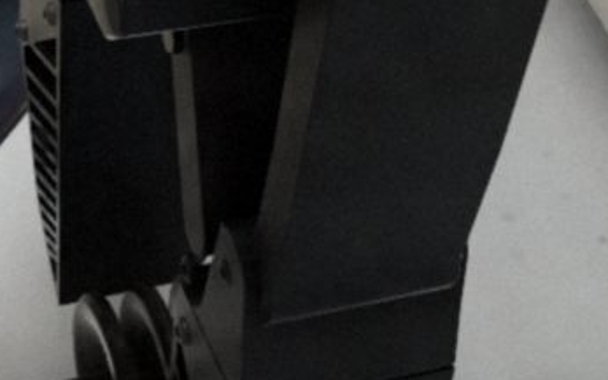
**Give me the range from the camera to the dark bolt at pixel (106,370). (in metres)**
0.267

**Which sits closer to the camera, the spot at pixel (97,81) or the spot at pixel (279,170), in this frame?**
spot at pixel (279,170)

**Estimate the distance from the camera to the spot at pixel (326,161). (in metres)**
0.160

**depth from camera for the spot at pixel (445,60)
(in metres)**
0.155

